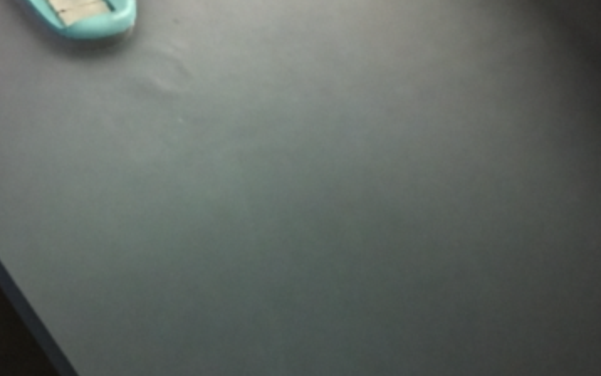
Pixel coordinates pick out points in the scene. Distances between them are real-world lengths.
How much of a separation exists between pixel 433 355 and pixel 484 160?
0.177 metres

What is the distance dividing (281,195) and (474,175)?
0.143m

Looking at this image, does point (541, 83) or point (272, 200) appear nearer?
point (272, 200)

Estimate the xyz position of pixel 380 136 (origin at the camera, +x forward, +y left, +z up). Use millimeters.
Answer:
(844, -55, 36)

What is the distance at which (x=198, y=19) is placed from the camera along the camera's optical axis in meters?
0.883

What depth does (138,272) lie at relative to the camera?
0.721m

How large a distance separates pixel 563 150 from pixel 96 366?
0.388 m

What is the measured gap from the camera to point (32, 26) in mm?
840

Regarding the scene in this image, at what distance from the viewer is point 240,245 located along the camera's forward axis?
753 millimetres

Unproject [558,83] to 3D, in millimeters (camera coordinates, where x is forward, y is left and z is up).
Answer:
(925, -193, 79)

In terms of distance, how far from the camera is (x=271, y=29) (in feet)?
2.931

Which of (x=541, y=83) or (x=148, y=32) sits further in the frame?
(x=541, y=83)

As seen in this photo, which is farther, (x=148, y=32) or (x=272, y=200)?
(x=148, y=32)

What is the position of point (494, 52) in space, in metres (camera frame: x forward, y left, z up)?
(0.932, -0.147, 0.103)

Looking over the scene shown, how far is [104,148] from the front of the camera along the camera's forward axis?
2.560 feet

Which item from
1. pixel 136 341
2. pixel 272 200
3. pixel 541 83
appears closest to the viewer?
pixel 136 341

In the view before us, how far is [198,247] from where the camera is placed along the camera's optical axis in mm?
744

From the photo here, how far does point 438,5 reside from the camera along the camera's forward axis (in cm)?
95.5

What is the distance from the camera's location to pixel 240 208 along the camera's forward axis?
2.535 feet

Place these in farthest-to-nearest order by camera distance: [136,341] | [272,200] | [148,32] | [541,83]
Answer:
[541,83], [148,32], [272,200], [136,341]

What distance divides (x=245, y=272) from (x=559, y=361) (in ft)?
0.659

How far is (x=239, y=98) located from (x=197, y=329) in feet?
0.656

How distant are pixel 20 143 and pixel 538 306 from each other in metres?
0.348
